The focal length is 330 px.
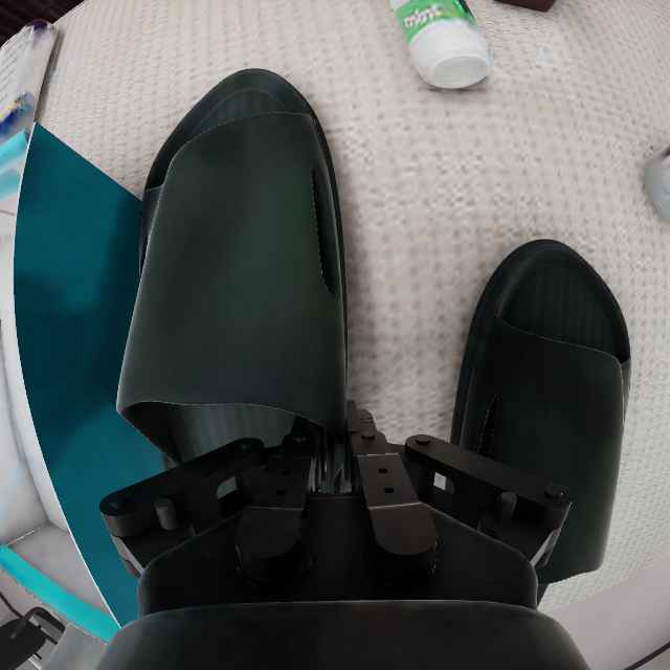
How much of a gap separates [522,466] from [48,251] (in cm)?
21.4

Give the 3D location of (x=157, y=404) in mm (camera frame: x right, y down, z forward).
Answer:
(-97, 38, 161)

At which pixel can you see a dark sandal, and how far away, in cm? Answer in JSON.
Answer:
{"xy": [236, 273], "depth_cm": 10.5}

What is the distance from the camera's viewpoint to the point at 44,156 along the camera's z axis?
0.081 meters

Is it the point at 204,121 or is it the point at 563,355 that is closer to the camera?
the point at 563,355

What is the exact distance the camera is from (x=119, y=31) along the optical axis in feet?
0.491

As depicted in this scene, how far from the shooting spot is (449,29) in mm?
102

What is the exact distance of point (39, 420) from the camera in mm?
92

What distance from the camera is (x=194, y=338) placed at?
3.92 inches

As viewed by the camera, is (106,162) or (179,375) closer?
(179,375)

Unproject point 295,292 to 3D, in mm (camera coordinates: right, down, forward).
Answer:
(-13, -14, 110)

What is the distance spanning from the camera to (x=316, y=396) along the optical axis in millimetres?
111

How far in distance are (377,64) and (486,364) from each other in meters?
0.174

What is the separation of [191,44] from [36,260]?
0.595 ft

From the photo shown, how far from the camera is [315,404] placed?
111 millimetres

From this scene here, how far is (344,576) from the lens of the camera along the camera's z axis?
0.052 m

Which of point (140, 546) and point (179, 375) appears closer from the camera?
point (140, 546)

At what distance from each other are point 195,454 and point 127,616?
0.398ft
